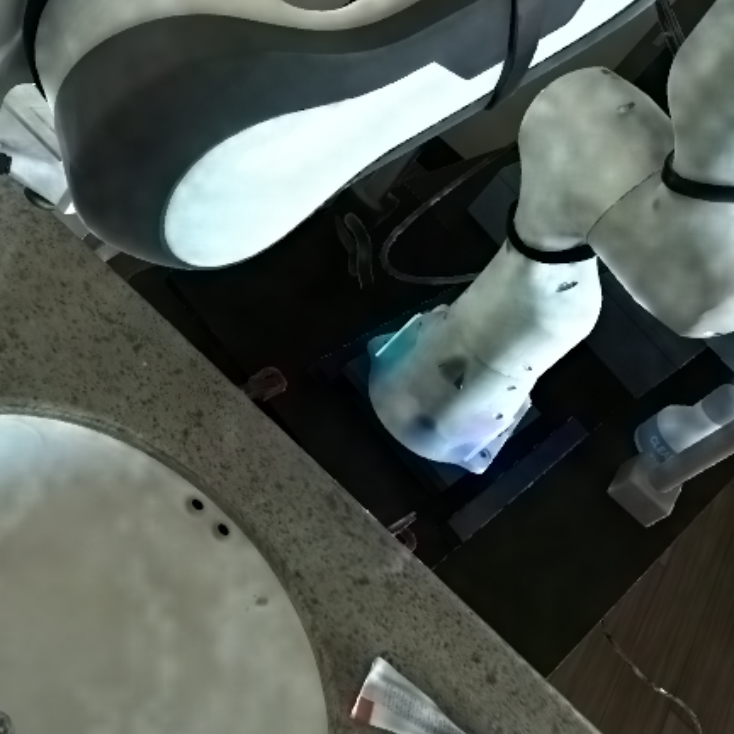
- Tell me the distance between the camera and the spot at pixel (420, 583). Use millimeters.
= 800
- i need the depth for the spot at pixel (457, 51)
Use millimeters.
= 316
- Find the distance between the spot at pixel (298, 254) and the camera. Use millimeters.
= 1113
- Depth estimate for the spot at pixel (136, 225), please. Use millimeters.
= 294
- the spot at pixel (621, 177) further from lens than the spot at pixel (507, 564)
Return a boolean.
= False
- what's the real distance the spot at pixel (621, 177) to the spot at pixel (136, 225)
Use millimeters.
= 545
